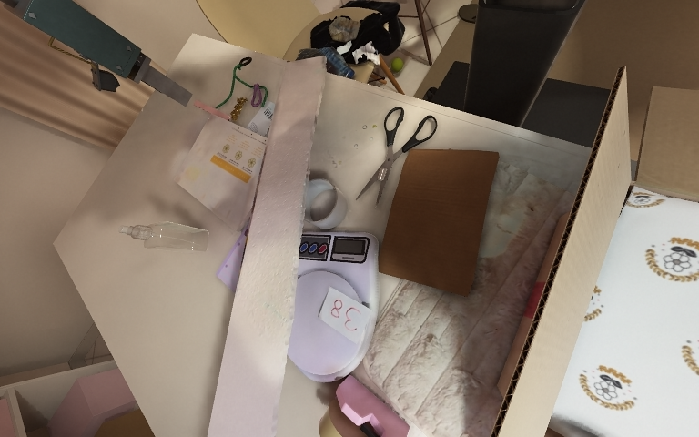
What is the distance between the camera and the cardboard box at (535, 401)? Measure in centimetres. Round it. 14
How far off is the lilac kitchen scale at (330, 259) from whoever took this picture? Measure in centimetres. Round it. 39
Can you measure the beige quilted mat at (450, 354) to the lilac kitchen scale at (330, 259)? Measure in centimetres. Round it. 21
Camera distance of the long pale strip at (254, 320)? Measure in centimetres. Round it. 30
